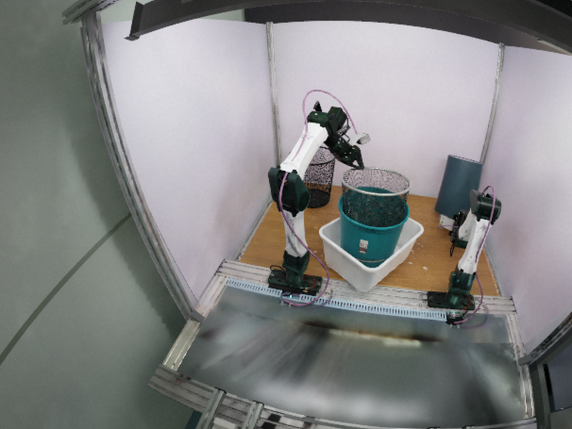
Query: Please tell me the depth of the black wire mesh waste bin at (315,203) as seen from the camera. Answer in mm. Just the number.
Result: 1408
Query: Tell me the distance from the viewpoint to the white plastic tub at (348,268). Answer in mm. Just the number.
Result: 904
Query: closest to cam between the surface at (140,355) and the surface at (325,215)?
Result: surface at (140,355)
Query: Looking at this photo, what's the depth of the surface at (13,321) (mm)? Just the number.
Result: 343
